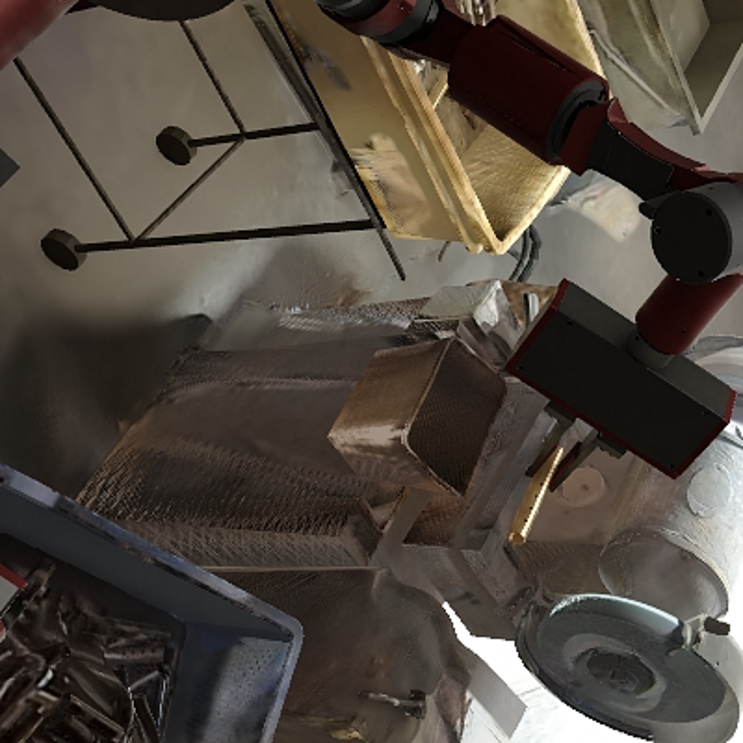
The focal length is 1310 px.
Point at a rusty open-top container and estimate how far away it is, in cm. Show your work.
Pixel: (439, 404)
Edges: (390, 482), (449, 336)
Size in the image = √((449 − 390)² + (482 − 336)²) = 157 px
Physical size ≈ 19.9 cm
Distance = focal length × physical size ÷ size in the image = 1310 × 19.9 ÷ 157 = 166.0 cm
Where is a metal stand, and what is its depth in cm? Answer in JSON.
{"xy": [69, 253], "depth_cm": 187.7}
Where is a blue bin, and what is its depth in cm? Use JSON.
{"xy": [227, 636], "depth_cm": 116.9}
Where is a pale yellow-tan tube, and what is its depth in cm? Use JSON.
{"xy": [519, 524], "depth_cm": 101.2}
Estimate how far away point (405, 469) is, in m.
1.616
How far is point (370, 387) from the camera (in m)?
1.673
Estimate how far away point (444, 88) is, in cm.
162.7
